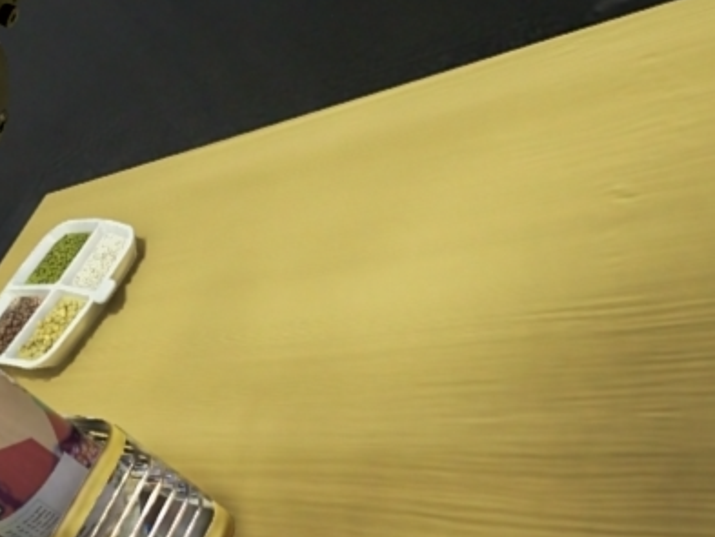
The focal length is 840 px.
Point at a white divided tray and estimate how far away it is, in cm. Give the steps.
Location: (59, 263)
Edge pixels: (5, 363), (112, 220)
Apparent size = sqrt((112 - 5)^2 + (363 - 220)^2) = 179 px
Physical size ≈ 16.0 cm
Depth = focal length * physical size / apparent size = 840 * 16.0 / 179 = 75.1 cm
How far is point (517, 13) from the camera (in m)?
1.272
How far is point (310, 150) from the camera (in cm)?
71.3
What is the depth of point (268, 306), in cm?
59.5
